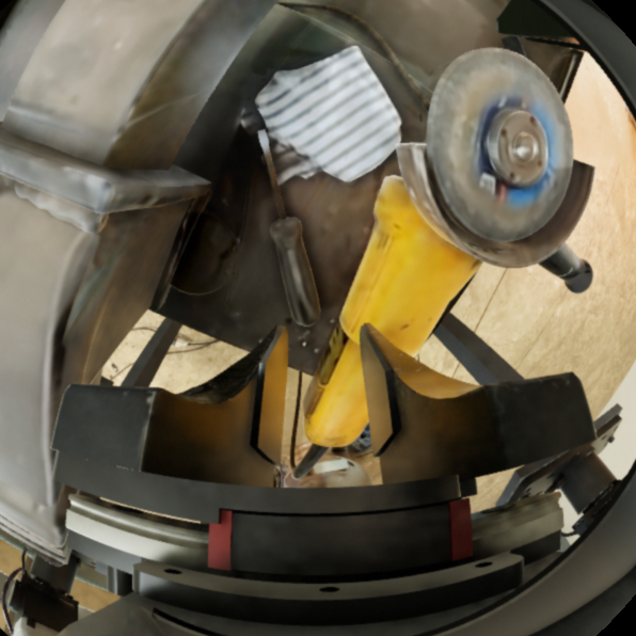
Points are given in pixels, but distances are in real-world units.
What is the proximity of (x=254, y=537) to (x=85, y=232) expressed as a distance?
8.0cm

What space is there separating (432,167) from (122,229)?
0.12 meters

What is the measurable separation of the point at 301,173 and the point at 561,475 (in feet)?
1.34

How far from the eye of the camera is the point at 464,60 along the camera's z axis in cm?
7.9

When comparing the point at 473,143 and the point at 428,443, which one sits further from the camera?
the point at 473,143

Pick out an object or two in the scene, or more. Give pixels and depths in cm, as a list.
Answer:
- dark handled screwdriver (306, 296): 19.9 cm
- yellow angle grinder (473, 179): 11.2 cm
- striped cloth rag (347, 106): 15.4 cm
- thin curved brown rod (404, 73): 15.0 cm

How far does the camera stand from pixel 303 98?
149 mm

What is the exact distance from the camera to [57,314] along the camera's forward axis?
0.06 m

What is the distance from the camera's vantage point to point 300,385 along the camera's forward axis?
1.490ft

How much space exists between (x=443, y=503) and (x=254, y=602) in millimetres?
24

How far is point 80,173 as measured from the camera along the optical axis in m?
0.05

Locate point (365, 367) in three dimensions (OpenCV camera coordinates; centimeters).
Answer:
(2.2, 2.3, 13.5)

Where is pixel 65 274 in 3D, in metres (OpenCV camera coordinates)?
(-0.066, -0.012, 0.058)

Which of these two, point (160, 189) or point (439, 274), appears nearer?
point (160, 189)

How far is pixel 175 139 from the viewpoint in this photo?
107 millimetres

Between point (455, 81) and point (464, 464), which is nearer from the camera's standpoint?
point (464, 464)

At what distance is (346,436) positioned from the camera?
0.743ft

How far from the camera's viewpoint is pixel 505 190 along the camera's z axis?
0.389 feet
